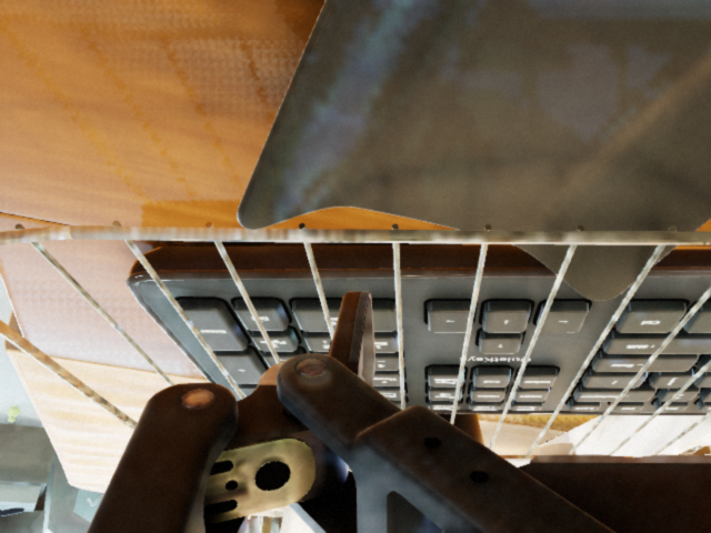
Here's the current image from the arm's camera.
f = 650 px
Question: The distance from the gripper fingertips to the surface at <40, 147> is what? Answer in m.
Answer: 0.133 meters

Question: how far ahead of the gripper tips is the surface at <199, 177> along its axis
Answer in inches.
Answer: 0.7 inches

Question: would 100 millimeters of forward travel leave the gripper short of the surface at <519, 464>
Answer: yes

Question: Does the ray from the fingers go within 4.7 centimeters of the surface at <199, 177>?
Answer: no

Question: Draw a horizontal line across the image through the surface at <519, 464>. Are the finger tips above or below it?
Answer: above

